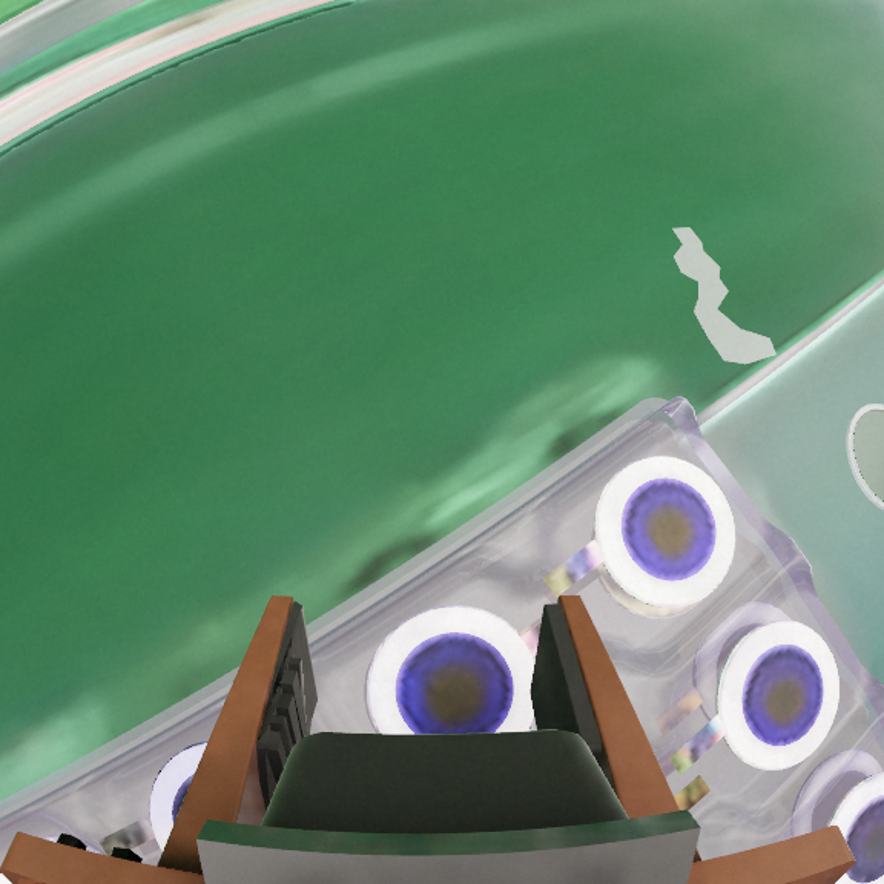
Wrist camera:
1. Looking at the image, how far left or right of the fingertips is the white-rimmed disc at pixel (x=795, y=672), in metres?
0.103 m to the right
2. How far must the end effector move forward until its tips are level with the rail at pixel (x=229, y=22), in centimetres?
25.6 cm
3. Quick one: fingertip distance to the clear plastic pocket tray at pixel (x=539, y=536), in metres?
0.048 m
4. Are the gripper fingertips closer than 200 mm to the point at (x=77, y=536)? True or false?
True
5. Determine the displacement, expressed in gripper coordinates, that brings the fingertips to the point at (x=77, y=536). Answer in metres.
0.118 m to the left, 0.019 m down, 0.067 m forward
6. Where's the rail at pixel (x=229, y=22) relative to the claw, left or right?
Left
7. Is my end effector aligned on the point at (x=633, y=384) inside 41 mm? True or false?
False
